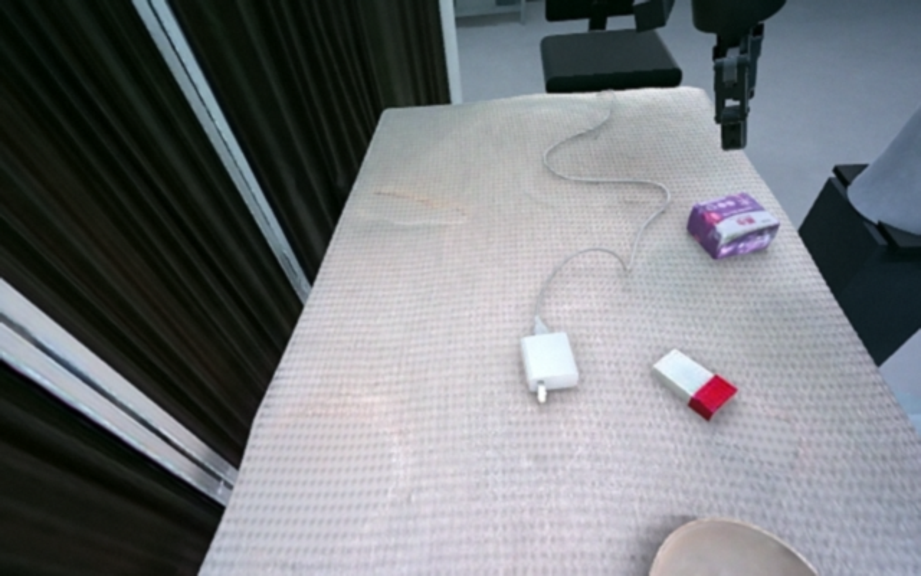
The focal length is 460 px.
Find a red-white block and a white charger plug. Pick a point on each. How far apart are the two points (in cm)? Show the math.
Red-white block: at (668, 372), depth ≈ 45.5 cm
White charger plug: at (560, 372), depth ≈ 45.2 cm
Offset across the image ≈ 10.7 cm
Depth offset = 45.5 - 45.2 = 0.3 cm
Straight-line distance = √(offset across the image² + depth offset²) = √(10.7² + 0.3²) = 10.7 cm
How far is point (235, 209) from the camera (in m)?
1.01
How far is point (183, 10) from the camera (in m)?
0.83
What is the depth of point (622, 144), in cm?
75.6
